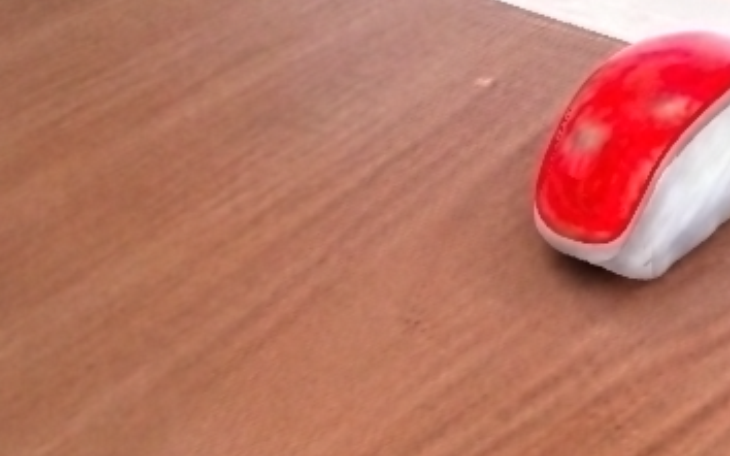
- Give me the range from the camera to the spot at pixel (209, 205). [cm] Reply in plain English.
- The spot at pixel (209, 205) sits about 33.8 centimetres away.
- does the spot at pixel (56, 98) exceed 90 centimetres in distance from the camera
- No
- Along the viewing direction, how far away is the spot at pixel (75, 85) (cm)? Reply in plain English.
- 38.4 centimetres or so.
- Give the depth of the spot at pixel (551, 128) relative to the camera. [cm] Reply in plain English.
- About 34.9 centimetres.
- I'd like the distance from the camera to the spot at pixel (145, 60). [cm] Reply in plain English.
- Depth: 39.0 centimetres.
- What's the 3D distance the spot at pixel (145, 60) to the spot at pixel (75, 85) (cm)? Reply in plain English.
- Close to 1.7 centimetres.
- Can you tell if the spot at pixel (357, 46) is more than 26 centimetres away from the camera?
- Yes
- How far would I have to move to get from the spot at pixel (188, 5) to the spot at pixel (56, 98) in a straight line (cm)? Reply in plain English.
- The distance is about 4.7 centimetres.
